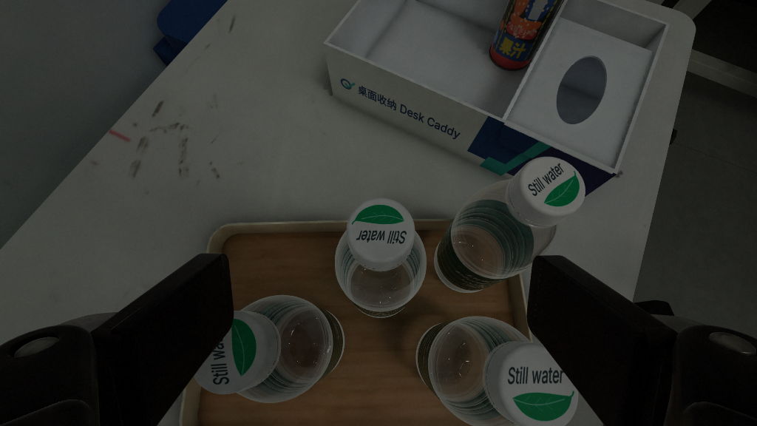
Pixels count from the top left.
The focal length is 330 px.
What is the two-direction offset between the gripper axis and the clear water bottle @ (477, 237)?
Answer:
Right by 5.9 cm; down by 1.9 cm
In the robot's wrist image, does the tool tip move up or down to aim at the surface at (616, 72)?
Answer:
Up
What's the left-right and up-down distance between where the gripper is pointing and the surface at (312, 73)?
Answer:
Left by 8.5 cm; up by 11.3 cm
